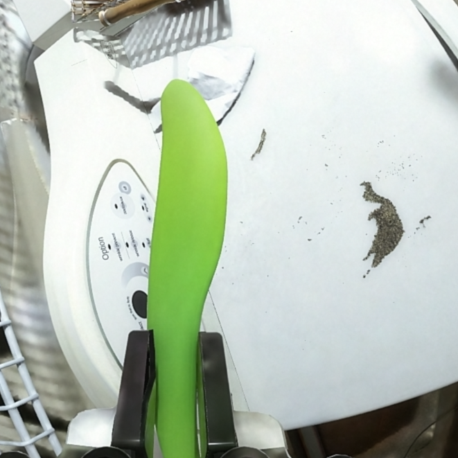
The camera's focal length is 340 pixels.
<question>What side-to-side motion aligns the claw with the wicker basket @ column 146, row 3?</question>
<answer>3.9 centimeters to the left</answer>
<question>Give the along-axis distance from the fingertip plane to the wicker basket @ column 146, row 3.</question>
<answer>about 34.4 centimeters</answer>
<question>Identify whether the end effector should move up or down in the wrist image to point at the wicker basket @ column 146, row 3.</question>
<answer>up</answer>
